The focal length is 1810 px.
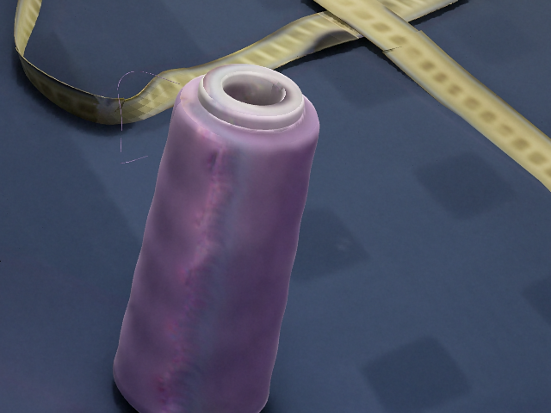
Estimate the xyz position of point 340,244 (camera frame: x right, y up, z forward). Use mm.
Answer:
(23, -13, 632)

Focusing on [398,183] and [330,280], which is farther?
[398,183]

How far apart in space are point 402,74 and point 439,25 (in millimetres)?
53

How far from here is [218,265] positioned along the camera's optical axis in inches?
19.68

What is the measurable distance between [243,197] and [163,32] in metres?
0.260

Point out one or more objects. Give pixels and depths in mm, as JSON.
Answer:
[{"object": "lilac thread spool", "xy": [223, 281], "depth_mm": 502}, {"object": "yellow measuring tape", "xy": [529, 152], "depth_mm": 704}]

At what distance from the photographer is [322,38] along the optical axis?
0.749m

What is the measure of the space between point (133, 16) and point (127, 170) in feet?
0.382

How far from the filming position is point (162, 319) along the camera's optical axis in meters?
0.514

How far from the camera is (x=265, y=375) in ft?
1.747

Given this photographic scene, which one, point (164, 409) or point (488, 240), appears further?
point (488, 240)

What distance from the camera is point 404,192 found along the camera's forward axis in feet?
2.192

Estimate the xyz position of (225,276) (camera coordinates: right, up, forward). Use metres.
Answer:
(-0.014, -0.019, 0.502)

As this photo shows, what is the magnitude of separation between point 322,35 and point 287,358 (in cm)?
21.5

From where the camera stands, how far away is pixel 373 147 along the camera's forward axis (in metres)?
0.691

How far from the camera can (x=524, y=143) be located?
0.709 meters

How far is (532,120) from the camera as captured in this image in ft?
2.399

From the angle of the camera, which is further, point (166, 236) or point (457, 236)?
point (457, 236)
